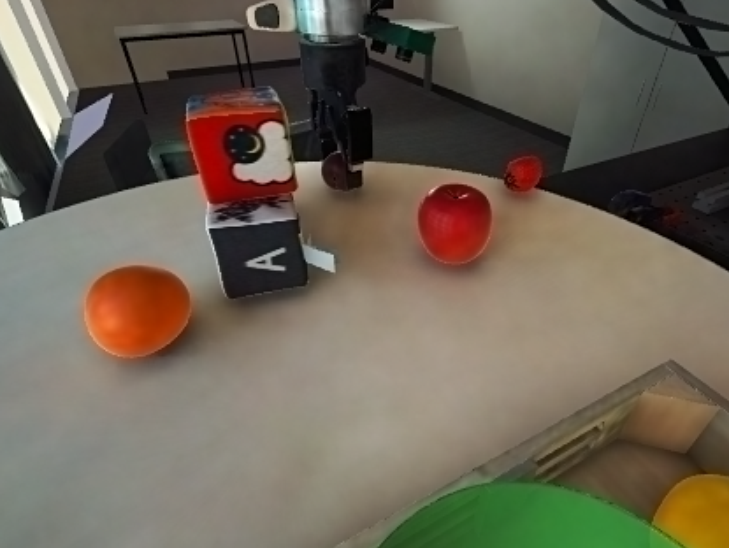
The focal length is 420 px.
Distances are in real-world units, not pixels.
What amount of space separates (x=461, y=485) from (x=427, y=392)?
10.9cm

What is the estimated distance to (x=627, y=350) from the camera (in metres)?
0.336

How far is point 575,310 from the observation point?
1.234ft

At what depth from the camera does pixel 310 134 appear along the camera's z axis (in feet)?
3.270

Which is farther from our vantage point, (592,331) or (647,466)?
(592,331)

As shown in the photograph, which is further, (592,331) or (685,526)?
(592,331)

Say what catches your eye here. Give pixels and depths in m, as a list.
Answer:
- orange fruit (137, 302): 0.315 m
- red apple (466, 225): 0.389 m

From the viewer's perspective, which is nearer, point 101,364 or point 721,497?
point 721,497

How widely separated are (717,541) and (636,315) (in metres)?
0.224

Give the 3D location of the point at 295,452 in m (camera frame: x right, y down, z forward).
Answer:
(-0.044, 0.116, 0.283)

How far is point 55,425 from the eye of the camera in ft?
1.016

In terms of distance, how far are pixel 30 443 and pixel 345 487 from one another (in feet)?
0.701

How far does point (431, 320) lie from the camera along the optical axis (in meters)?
0.374

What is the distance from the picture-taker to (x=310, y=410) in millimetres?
308

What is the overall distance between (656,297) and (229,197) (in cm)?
40.7

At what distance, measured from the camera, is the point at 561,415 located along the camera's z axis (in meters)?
0.293

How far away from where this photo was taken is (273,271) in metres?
0.389

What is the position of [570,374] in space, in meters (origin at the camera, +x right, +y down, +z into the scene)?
(0.160, 0.078, 0.320)
